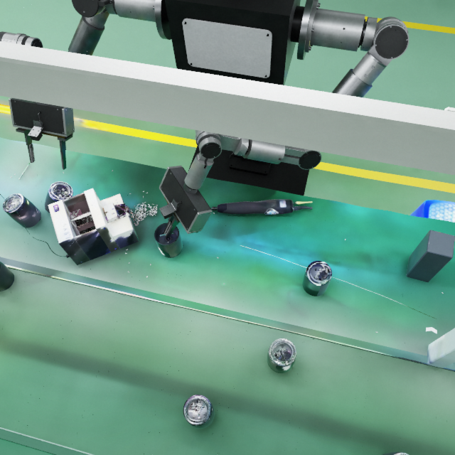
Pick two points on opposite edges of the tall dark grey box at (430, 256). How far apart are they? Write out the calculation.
Actual size ≈ 8.9 cm
Opposite edges: (417, 246), (443, 266)
Apparent size = √((443 − 417)² + (266 − 246)²) = 33 px
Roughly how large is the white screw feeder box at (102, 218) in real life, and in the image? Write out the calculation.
Actual size ≈ 21.0 cm
Opposite edges: (56, 236), (129, 208)
Apparent size = √((129 − 56)² + (236 − 208)²) = 78 px
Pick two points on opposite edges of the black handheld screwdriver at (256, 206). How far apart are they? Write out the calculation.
Actual size ≈ 26.9 cm
Opposite edges: (217, 206), (307, 206)
Apparent size = 307 − 217 = 90 px
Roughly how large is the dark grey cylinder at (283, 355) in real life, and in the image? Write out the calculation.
Actual size ≈ 7.0 cm
Opposite edges: (267, 355), (296, 355)
Apparent size = 296 − 267 = 29 px
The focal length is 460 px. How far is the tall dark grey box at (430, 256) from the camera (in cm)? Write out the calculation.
Depth = focal length × actual size / apparent size = 460 × 8.9 / 33 = 124.1 cm
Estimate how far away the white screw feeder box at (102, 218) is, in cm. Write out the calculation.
Depth = focal length × actual size / apparent size = 460 × 21.0 / 78 = 123.8 cm
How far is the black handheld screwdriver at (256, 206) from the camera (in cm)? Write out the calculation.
Depth = focal length × actual size / apparent size = 460 × 26.9 / 90 = 137.5 cm
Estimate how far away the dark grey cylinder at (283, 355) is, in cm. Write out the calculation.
Depth = focal length × actual size / apparent size = 460 × 7.0 / 29 = 111.0 cm
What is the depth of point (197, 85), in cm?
46.1
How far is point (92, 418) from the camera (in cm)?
113.8
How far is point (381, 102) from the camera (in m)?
0.442
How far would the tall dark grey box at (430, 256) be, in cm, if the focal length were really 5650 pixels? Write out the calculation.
Depth = focal length × actual size / apparent size = 5650 × 8.9 / 33 = 1523.8 cm
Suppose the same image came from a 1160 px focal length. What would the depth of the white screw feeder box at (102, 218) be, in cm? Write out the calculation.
Depth = focal length × actual size / apparent size = 1160 × 21.0 / 78 = 312.3 cm
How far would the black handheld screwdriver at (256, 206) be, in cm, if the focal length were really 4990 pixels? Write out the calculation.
Depth = focal length × actual size / apparent size = 4990 × 26.9 / 90 = 1491.5 cm
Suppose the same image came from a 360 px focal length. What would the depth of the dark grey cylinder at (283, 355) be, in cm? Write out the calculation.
Depth = focal length × actual size / apparent size = 360 × 7.0 / 29 = 86.9 cm
